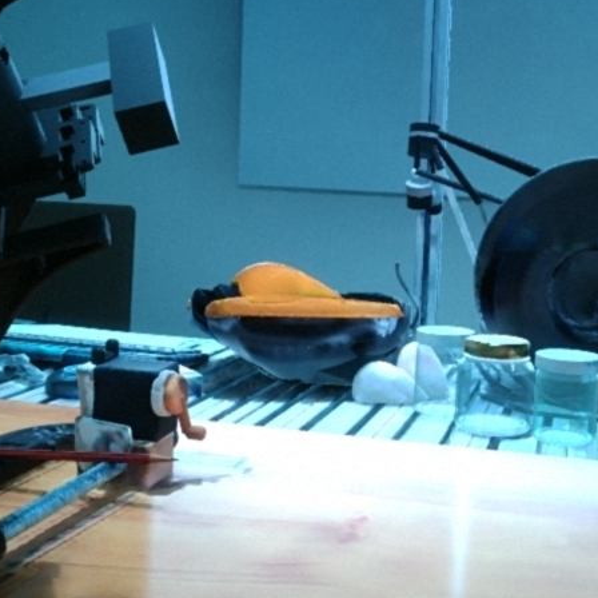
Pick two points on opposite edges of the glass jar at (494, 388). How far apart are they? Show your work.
Actual span ~ 7.4 cm
Endpoints: (491, 436), (496, 359)
Span in pixels = sqrt((496 - 491)**2 + (436 - 359)**2) = 77 px
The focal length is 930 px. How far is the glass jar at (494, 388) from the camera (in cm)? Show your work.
Distance from the camera = focal length * actual span / span in pixels = 930 * 7.4 / 77 = 89.4 cm
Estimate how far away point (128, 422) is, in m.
0.681
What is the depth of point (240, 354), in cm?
103.2
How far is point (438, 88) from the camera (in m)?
1.211
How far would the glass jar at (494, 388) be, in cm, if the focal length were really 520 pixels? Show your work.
Distance from the camera = focal length * actual span / span in pixels = 520 * 7.4 / 77 = 50.0 cm
